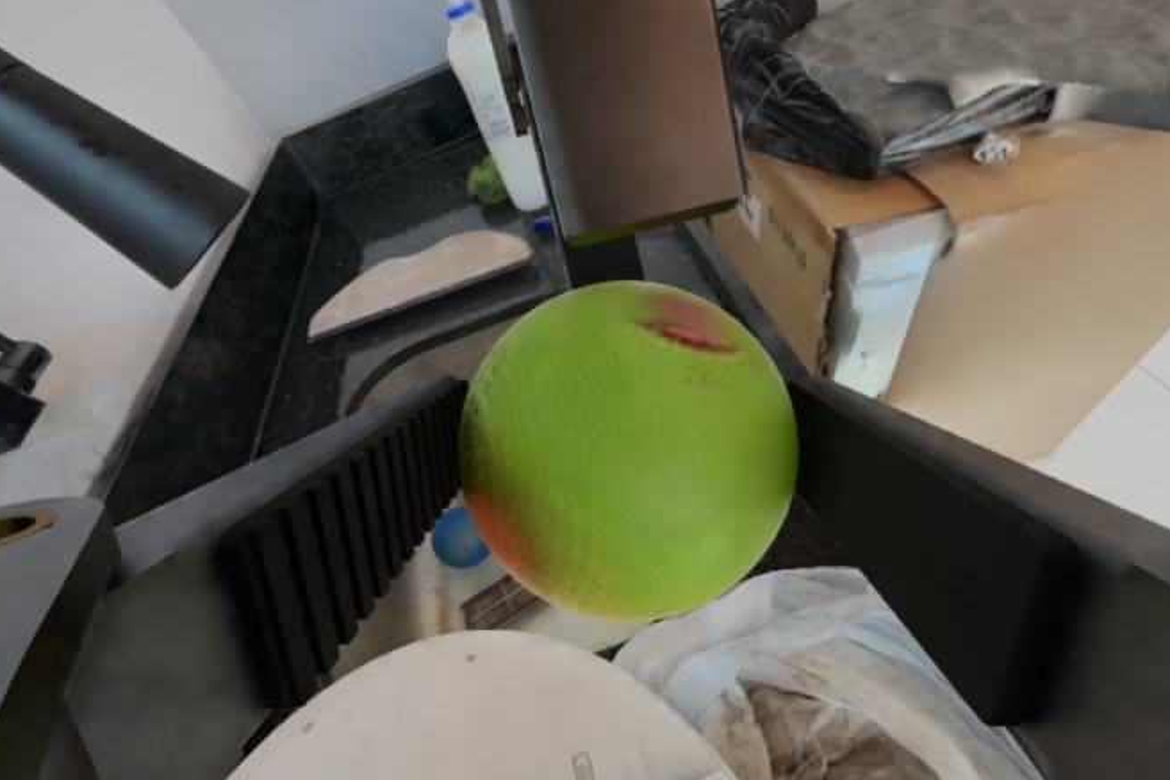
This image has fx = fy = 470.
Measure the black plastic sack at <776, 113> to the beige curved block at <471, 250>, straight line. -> 17.0 inches.
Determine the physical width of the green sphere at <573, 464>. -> 2.3 inches.
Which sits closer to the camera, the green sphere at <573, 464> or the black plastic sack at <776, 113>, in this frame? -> The green sphere.
